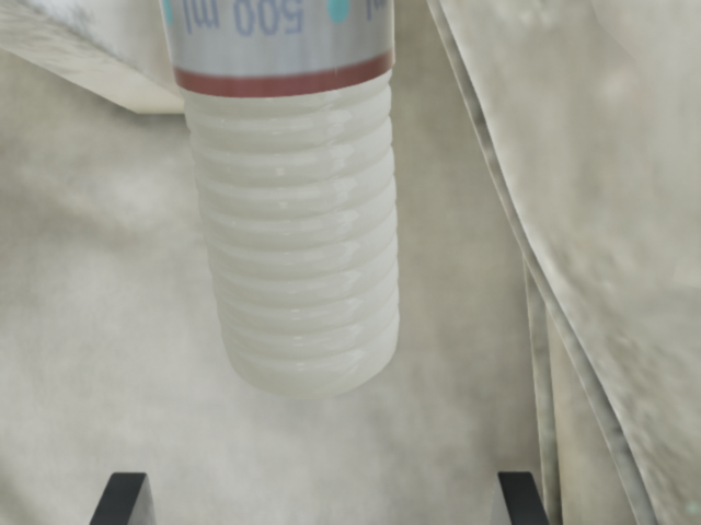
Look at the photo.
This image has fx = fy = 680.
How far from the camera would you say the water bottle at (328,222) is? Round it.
Around 19 cm.
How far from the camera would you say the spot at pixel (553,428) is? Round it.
Around 18 cm.
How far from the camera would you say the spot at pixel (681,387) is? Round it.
Around 11 cm.
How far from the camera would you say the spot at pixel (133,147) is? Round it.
Around 25 cm.
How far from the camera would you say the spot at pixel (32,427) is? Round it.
Around 25 cm.
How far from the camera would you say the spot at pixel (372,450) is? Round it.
Around 23 cm.
